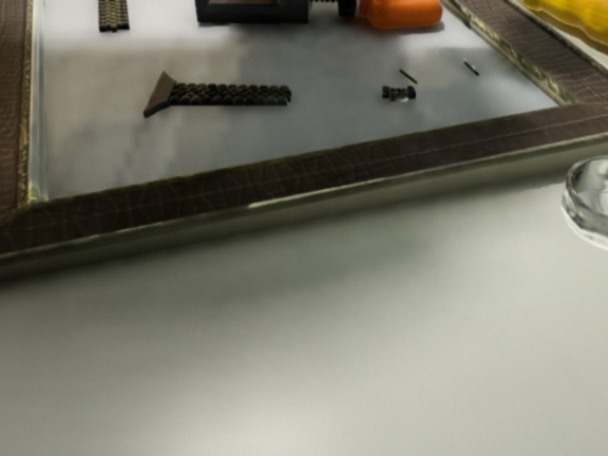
What's the depth of point x=508, y=7 in this frame? Answer: 32.2 centimetres
Report the depth value at the watch band at x=220, y=95. Answer: 26.6 centimetres
Does point x=472, y=172 lie farther from the camera than the link at x=390, y=93? Yes or no? Answer: no
Point x=139, y=35: less than 20 centimetres from camera? Yes or no? Answer: no
Estimate the distance from the camera to point x=14, y=53. Answer: 29.2 centimetres
